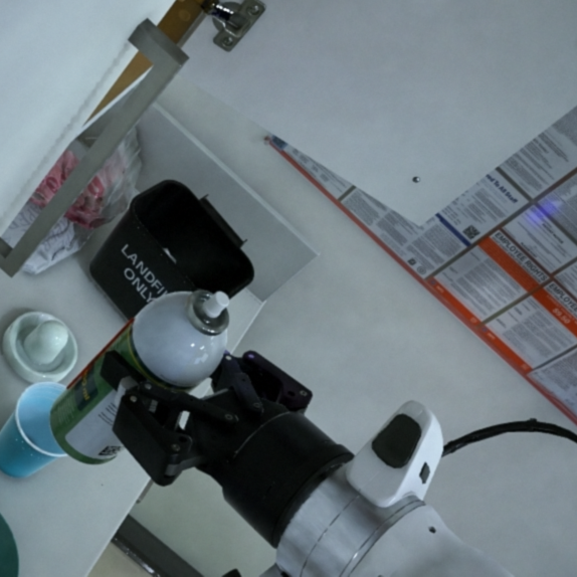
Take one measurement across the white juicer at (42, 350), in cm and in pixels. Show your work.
Actual span ≈ 9.8 cm
Endpoints: (13, 321), (66, 374)
Span in pixels = √((66 − 13)² + (374 − 321)²) = 75 px
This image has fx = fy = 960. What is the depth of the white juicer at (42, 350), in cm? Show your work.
Distance from the camera = focal length × actual span / span in pixels = 960 × 9.8 / 75 = 125.4 cm
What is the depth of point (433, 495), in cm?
170.1
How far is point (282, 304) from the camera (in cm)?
158.7
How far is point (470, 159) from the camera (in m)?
1.005
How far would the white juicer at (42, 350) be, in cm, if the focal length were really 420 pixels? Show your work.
Distance from the camera = focal length × actual span / span in pixels = 420 × 9.8 / 75 = 54.9 cm
